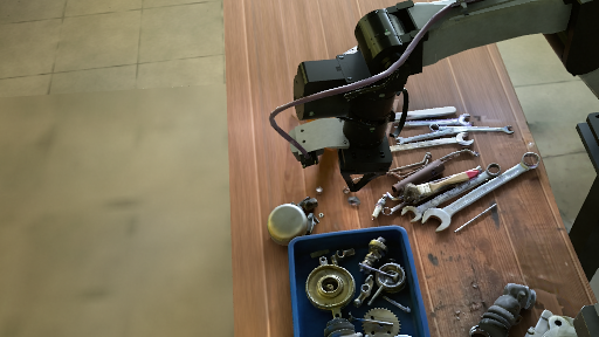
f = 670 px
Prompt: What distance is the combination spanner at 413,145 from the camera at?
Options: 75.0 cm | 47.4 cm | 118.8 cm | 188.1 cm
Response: 118.8 cm

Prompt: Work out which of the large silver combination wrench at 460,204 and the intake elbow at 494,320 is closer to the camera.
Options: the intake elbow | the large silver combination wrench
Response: the intake elbow

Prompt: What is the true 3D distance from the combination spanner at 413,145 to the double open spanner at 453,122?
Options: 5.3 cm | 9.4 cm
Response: 9.4 cm

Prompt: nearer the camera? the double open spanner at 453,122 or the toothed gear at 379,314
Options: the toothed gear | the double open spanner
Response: the toothed gear

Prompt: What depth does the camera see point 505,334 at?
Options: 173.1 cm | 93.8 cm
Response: 93.8 cm

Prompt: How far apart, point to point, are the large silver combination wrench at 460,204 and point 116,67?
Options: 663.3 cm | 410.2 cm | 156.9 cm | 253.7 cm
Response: 156.9 cm

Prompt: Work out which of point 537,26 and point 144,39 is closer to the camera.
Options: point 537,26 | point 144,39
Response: point 537,26

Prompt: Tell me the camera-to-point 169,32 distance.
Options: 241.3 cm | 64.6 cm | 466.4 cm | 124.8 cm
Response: 241.3 cm

